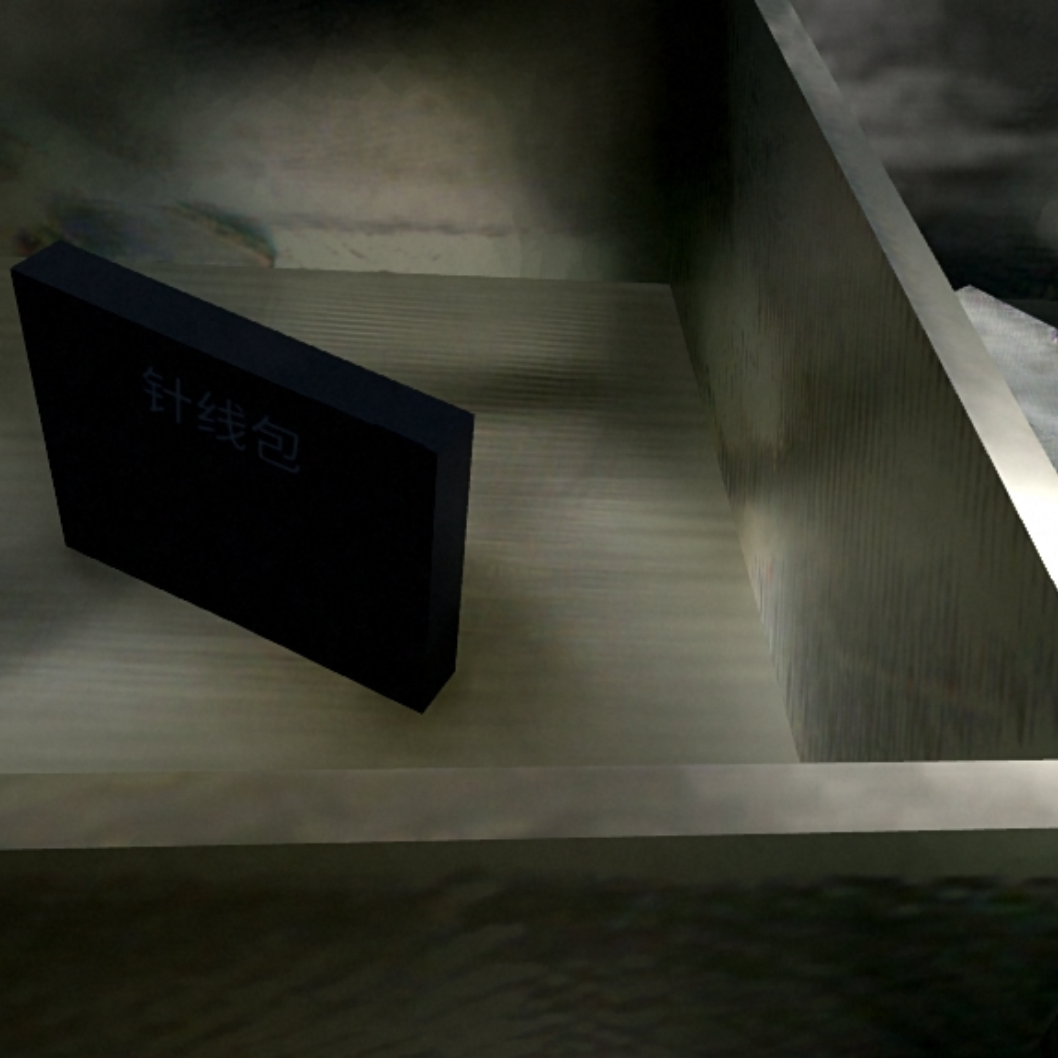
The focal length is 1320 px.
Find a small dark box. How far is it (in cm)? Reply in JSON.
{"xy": [250, 518], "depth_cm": 20.4}
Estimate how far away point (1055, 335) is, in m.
0.268
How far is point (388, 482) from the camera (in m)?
0.186
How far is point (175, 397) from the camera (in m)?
0.196
